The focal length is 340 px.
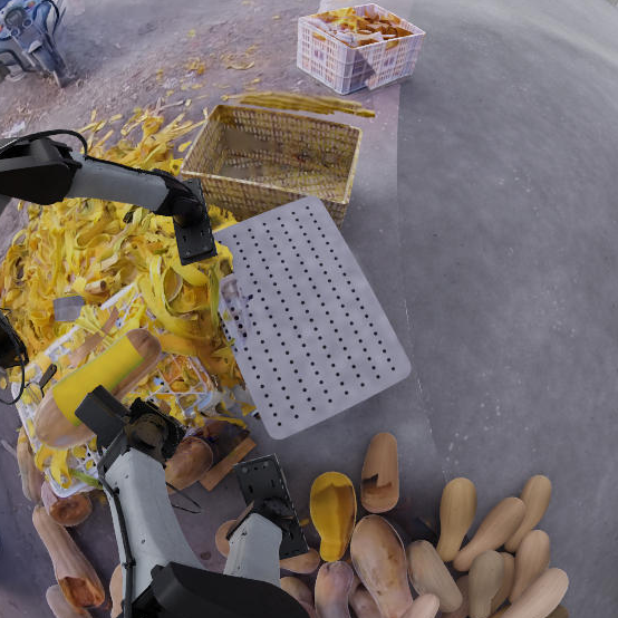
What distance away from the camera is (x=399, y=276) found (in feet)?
3.486

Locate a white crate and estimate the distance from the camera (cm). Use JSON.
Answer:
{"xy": [350, 44], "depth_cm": 106.4}

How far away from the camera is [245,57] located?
1.459m

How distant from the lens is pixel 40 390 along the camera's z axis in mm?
620

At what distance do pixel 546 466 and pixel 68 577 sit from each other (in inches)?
62.04

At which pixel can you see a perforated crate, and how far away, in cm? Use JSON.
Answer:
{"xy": [325, 366], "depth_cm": 69.5}

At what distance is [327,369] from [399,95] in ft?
4.570

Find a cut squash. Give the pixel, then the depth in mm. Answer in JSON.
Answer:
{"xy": [73, 570], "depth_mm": 607}

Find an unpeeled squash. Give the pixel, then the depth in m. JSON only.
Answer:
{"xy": [375, 556], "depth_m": 0.675}

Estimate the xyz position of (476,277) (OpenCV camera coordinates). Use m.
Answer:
(0.588, -0.108, 1.075)

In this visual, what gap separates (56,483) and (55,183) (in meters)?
0.697

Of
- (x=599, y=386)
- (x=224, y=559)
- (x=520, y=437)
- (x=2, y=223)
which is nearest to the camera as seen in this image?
(x=224, y=559)

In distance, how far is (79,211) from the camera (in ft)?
3.072

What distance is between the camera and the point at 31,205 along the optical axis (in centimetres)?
108.3

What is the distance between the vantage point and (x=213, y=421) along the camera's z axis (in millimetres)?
906

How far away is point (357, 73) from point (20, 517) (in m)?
2.192

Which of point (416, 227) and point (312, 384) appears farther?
point (416, 227)

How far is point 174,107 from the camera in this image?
130.3 cm

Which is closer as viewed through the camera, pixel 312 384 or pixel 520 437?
pixel 312 384

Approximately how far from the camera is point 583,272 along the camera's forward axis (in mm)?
1115

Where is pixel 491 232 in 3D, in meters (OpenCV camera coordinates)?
(0.699, -0.286, 1.135)
